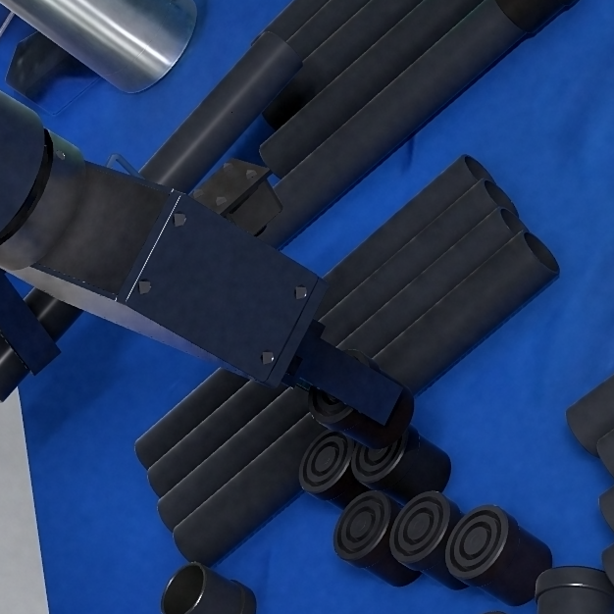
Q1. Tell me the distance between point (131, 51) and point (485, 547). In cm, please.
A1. 53.0 centimeters

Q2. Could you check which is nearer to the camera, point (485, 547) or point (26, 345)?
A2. point (485, 547)

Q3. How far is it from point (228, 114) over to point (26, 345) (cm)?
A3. 14.8 centimeters

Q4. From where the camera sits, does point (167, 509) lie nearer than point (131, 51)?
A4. yes

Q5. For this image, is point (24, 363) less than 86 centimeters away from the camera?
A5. no

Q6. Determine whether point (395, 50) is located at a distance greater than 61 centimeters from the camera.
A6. yes

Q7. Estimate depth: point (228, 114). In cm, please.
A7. 121.2 centimeters

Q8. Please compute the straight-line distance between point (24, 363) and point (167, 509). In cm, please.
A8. 9.5 centimeters

